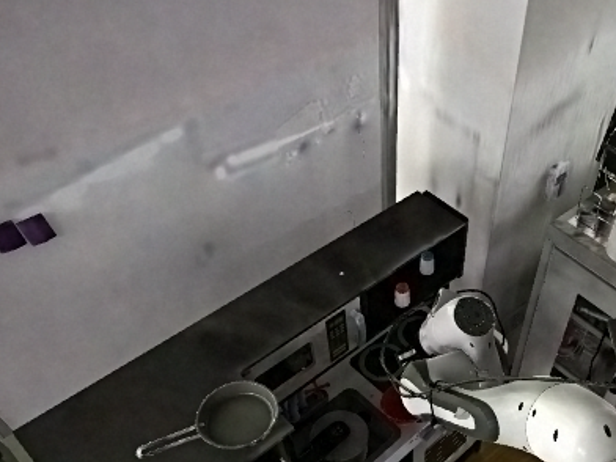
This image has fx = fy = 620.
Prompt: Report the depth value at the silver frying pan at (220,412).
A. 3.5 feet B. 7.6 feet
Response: A. 3.5 feet

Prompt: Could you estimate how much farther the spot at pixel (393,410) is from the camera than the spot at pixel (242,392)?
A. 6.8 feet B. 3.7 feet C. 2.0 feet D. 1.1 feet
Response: D. 1.1 feet

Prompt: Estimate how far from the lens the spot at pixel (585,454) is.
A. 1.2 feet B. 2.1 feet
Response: B. 2.1 feet

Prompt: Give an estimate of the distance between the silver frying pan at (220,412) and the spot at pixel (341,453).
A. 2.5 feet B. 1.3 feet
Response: B. 1.3 feet

